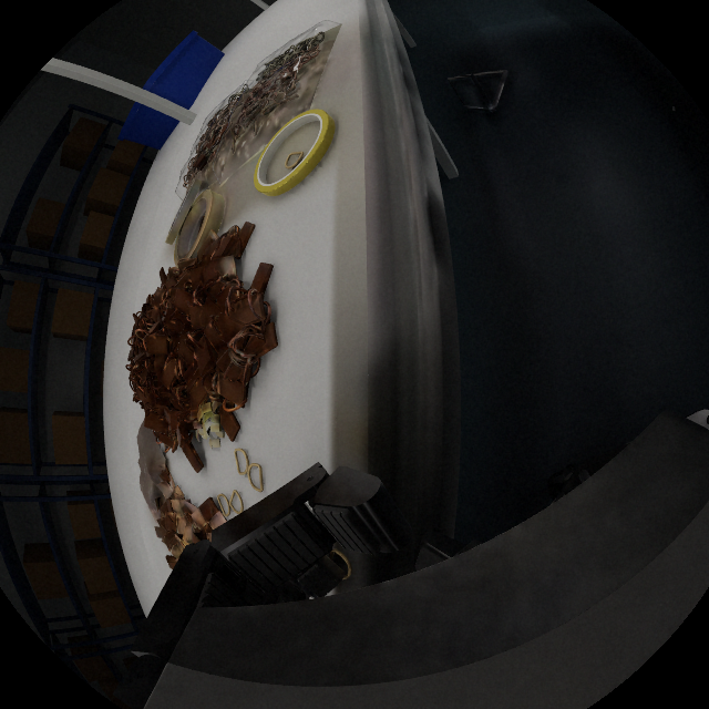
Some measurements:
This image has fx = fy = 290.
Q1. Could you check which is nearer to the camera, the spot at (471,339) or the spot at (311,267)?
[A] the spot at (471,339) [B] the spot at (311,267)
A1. [B] the spot at (311,267)

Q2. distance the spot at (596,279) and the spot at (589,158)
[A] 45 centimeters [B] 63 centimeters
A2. [A] 45 centimeters

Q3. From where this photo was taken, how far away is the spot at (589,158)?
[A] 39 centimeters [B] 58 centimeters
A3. [B] 58 centimeters

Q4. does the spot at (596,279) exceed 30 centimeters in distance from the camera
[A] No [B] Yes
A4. [B] Yes

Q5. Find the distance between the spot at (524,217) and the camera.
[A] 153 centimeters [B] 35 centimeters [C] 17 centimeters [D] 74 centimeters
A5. [D] 74 centimeters

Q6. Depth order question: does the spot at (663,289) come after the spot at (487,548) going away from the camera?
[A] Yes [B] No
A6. [A] Yes

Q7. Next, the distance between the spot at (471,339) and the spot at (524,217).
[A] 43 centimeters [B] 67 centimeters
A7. [A] 43 centimeters

